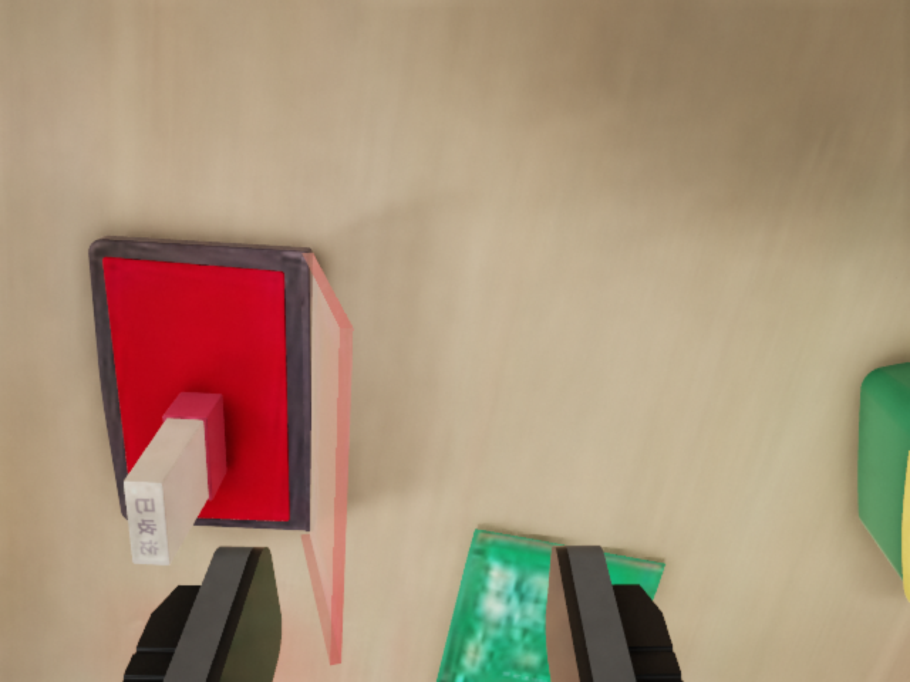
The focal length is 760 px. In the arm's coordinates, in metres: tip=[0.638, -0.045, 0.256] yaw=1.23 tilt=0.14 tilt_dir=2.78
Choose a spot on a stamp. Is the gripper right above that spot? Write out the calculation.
Stamp: pixel (154, 495)
Spot straight below the gripper: (437, 252)
Error right in the picture ≈ -0.092 m
Error up in the picture ≈ -0.062 m
Picture right, in the arm's axes = (cos(yaw), sin(yaw)) = (cos(1.23), sin(1.23)) = (0.334, 0.942)
Picture up, in the arm's axes = (-sin(yaw), cos(yaw)) = (-0.942, 0.334)
Move = error right × picture right + error up × picture up = -0.092 × (0.334, 0.942) + (-0.062) × (-0.942, 0.334) = (0.028, -0.107) m
Goal = tip + move = (0.638, -0.045) + (0.028, -0.107) = (0.666, -0.152) m
Distance to move = √(0.028² + (-0.107)²) = 0.111 m
Lined up (within 0.02 m)? 0.111 ≥ 0.02, so no
